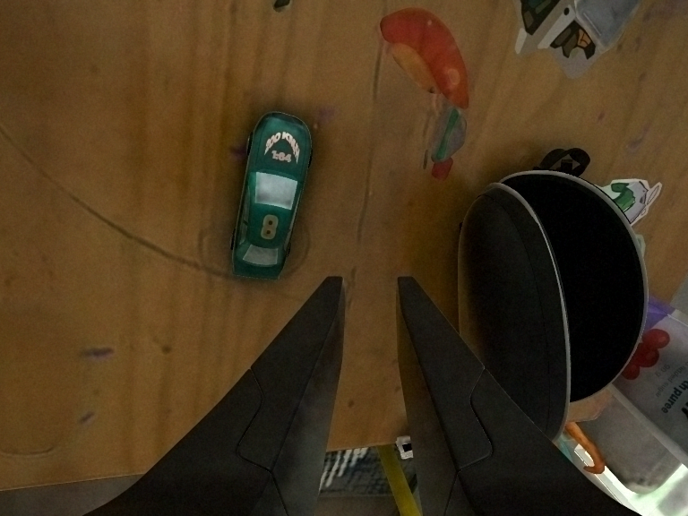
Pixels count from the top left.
### Can you tell how far the yellow bar at (411,508) is from the camera?
1.213 metres

### Can you tell how far the green toy car at (270,201) is from the camera?
0.146 metres

### Can you tell how far the black oval case at (553,322) is from the camera?
0.137 metres

